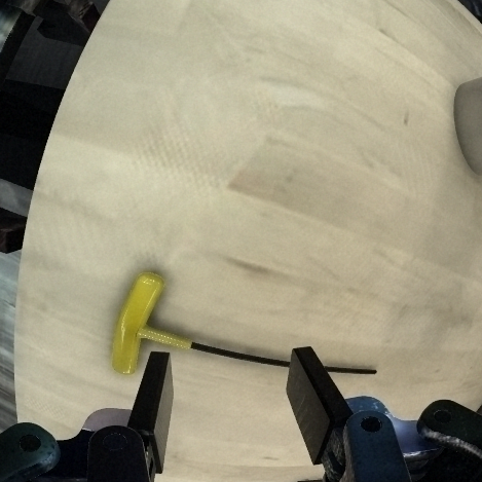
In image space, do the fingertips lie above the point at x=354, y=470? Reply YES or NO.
YES.

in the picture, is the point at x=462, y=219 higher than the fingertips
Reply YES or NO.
YES.

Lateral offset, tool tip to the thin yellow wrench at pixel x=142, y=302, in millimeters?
About 49 mm left.

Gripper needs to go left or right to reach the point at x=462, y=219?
Hmm, right.

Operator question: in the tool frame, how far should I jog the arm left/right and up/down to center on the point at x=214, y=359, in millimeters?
Move 4 mm left and 57 mm down.

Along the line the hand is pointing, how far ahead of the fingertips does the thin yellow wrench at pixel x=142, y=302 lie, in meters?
Something like 0.072 m.

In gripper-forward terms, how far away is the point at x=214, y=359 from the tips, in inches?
Approximately 3.4 in.

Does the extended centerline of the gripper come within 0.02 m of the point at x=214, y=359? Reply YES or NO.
NO.

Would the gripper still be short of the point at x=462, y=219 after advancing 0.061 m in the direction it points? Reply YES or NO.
YES.

